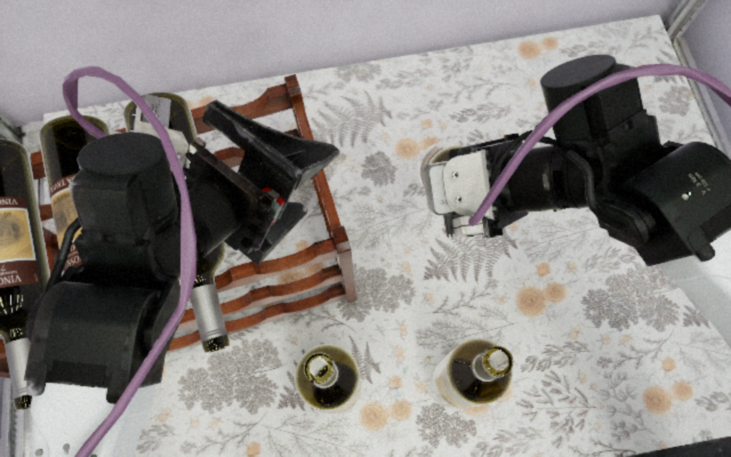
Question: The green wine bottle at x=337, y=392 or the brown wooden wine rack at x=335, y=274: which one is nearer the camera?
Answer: the green wine bottle

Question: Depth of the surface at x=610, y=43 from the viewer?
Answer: 103.3 cm

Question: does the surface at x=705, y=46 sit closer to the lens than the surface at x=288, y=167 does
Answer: no

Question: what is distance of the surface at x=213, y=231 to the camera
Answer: 46.9 cm

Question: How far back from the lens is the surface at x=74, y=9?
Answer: 81.0 cm

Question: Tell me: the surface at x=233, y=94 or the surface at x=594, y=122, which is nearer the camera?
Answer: the surface at x=594, y=122

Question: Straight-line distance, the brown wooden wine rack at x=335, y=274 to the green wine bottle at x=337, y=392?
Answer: 15.9 cm

